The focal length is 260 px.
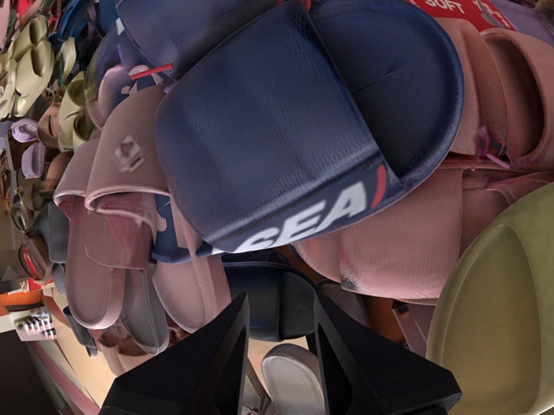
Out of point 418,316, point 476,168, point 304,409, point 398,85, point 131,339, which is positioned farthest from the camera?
point 131,339

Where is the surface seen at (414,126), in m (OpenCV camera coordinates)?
(0.066, -0.039, 0.107)

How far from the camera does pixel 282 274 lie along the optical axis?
31.5 cm

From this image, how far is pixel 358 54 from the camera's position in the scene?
0.11 metres

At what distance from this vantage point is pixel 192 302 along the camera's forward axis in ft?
0.65

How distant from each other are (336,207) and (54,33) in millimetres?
792

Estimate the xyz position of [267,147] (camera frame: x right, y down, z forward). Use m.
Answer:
(-0.004, -0.024, 0.098)

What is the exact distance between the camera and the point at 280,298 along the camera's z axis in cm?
33.0

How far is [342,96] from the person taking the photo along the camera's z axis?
86 millimetres

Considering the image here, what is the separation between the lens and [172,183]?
0.378 ft

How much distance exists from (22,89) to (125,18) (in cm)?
56.9

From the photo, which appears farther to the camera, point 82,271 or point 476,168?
point 82,271

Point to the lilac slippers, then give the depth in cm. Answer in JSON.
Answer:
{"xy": [35, 152], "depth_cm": 48.4}

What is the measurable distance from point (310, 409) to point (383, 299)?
0.664 ft

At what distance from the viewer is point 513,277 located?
0.258ft

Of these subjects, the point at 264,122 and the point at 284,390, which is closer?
the point at 264,122

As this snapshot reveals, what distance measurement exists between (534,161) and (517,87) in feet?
0.19

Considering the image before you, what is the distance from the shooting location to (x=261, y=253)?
0.38m
